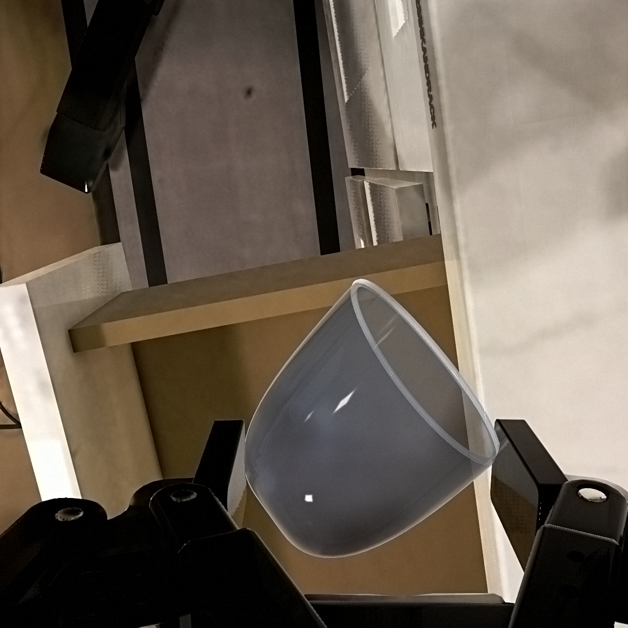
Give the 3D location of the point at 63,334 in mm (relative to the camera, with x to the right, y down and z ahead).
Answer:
(-123, 10, 369)

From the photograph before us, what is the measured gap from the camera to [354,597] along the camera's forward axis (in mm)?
109

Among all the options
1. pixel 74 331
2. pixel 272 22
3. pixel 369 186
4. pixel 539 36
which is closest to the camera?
pixel 539 36

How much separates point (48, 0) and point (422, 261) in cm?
96.6

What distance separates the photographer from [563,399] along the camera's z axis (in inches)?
11.17

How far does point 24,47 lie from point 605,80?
1.067 metres

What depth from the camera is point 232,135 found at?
1147mm

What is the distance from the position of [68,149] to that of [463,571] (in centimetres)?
80.9

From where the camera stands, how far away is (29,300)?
33.5cm

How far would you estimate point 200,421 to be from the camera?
0.495m

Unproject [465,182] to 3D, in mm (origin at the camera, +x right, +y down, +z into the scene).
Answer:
(54, -47, 268)

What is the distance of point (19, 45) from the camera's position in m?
1.128

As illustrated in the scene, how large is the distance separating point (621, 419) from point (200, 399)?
28.1 cm

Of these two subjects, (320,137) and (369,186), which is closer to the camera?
(369,186)

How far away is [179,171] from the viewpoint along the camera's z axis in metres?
1.156

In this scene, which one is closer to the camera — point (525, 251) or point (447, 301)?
point (525, 251)

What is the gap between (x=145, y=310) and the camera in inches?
15.30
